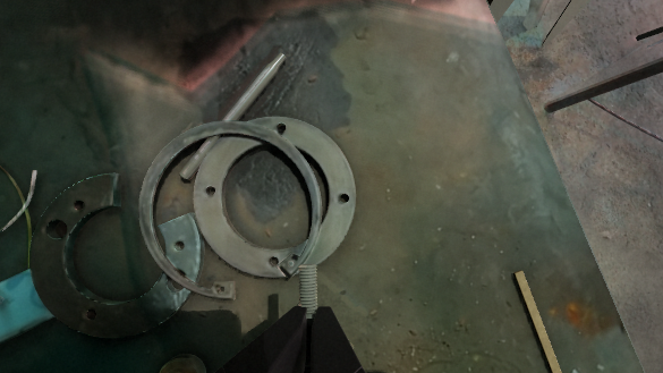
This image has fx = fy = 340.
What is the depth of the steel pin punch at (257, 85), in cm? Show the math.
Physical size ~ 4.3 cm
Endpoints: (230, 120), (283, 54)
Size in pixels = sqrt((283 - 230)**2 + (120 - 54)**2) = 85 px
Depth = focal length * physical size / size in pixels = 340 * 4.3 / 85 = 17.2 cm
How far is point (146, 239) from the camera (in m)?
0.163
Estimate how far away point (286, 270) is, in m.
0.166
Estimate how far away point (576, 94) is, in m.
1.049
